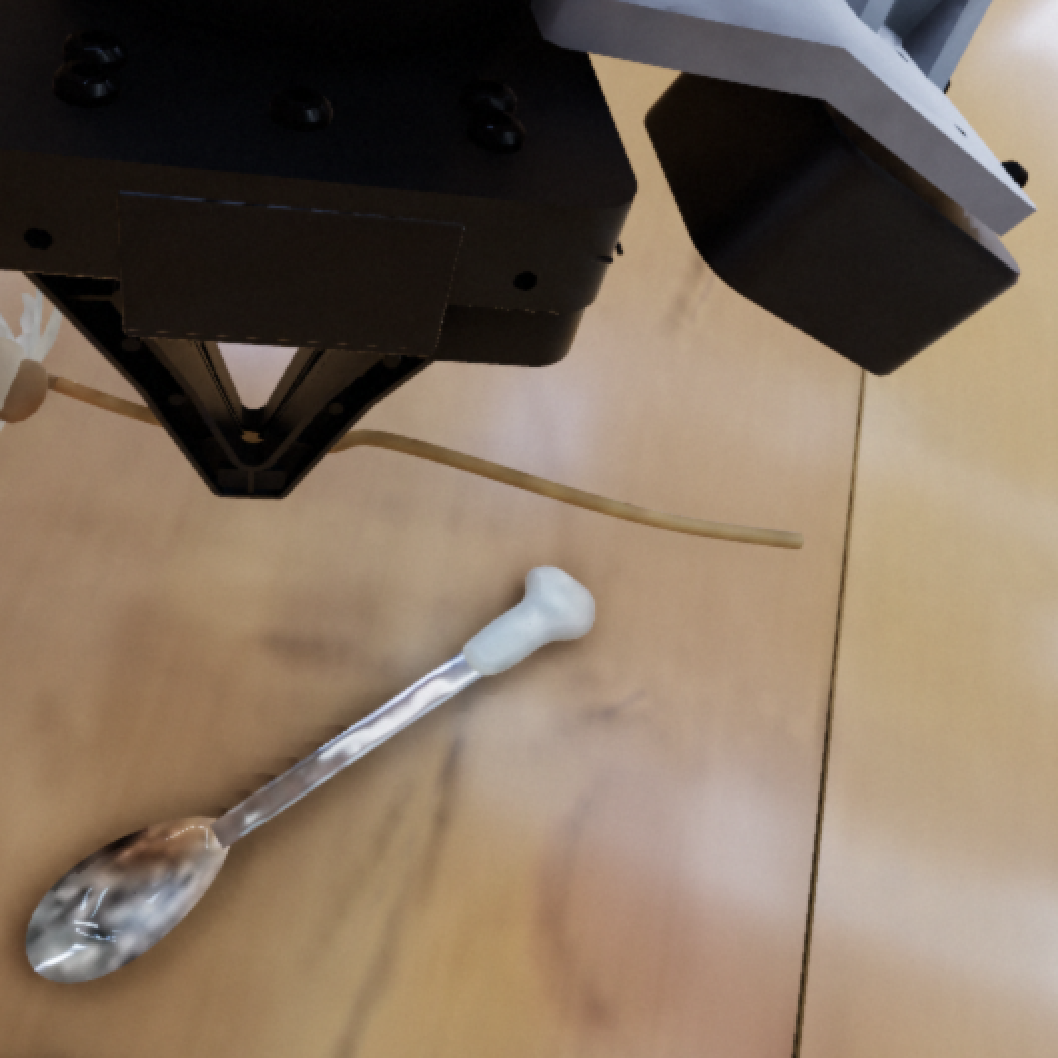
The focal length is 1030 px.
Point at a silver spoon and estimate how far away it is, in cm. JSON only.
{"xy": [77, 910], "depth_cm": 21.7}
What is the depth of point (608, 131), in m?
0.106
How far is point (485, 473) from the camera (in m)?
0.202
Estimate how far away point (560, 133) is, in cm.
10.4
